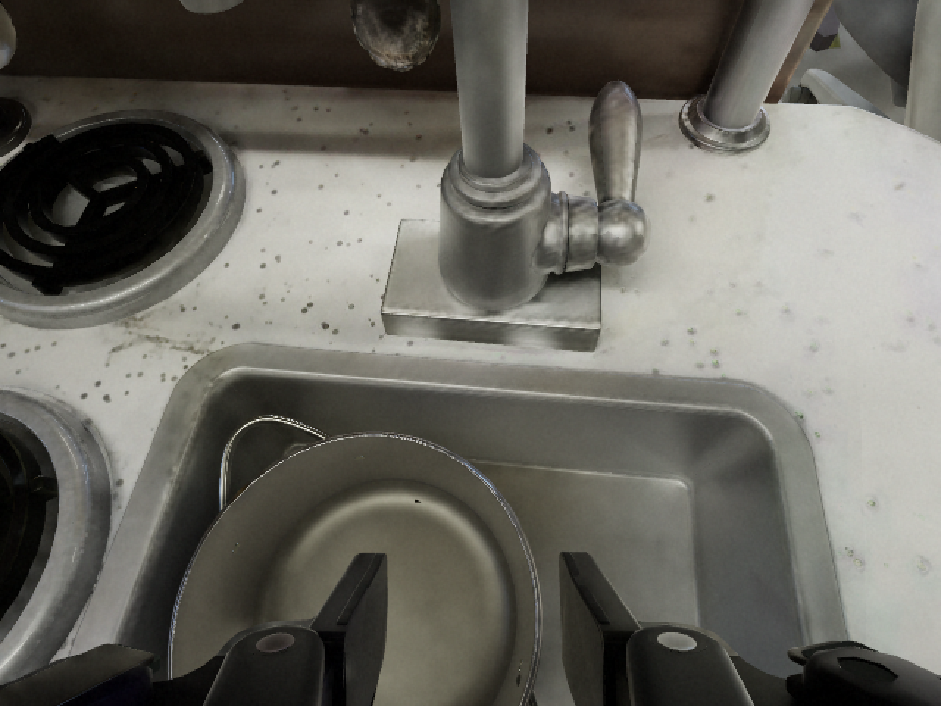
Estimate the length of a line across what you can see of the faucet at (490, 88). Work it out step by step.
True size ≈ 1.8 cm
Opposite edges: (457, 88), (524, 88)
Apparent size = 524 − 457 = 67 px
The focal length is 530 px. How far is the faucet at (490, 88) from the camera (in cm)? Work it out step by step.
Distance = focal length × true size ÷ apparent size = 530 × 1.8 ÷ 67 = 14.2 cm
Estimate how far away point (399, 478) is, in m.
0.258
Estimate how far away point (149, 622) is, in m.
0.191
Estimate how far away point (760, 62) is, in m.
0.236
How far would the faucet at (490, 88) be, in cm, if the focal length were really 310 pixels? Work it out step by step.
Distance = focal length × true size ÷ apparent size = 310 × 1.8 ÷ 67 = 8.3 cm
